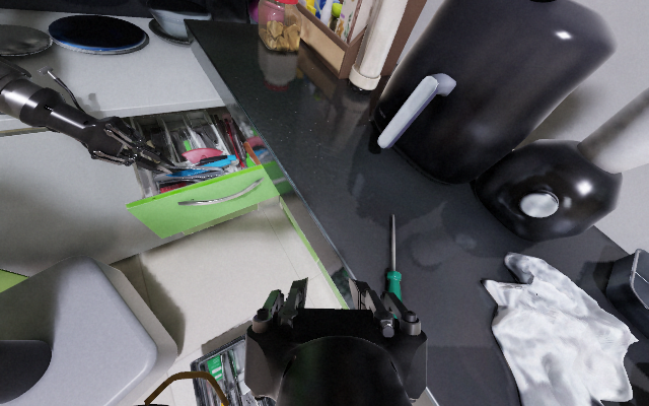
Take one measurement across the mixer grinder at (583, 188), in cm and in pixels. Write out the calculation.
True size ≈ 14.0 cm
Opposite edges: (561, 140), (599, 221)
Size in the image = √((599 - 561)² + (221 - 140)²) = 89 px
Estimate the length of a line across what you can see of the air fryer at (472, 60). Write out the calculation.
True size ≈ 23.1 cm
Opposite edges: (432, 18), (536, 127)
Size in the image = √((536 - 432)² + (127 - 18)²) = 151 px
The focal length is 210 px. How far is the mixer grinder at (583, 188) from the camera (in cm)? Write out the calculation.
Distance = focal length × true size / size in the image = 210 × 14.0 / 89 = 33.0 cm
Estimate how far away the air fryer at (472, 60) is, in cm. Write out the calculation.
Distance = focal length × true size / size in the image = 210 × 23.1 / 151 = 32.1 cm
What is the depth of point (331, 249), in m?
0.295
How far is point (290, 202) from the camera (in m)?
0.365
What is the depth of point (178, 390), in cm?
75.5
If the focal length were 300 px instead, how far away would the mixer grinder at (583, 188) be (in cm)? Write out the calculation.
Distance = focal length × true size / size in the image = 300 × 14.0 / 89 = 47.2 cm
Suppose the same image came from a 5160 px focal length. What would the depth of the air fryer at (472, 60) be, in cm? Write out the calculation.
Distance = focal length × true size / size in the image = 5160 × 23.1 / 151 = 789.4 cm
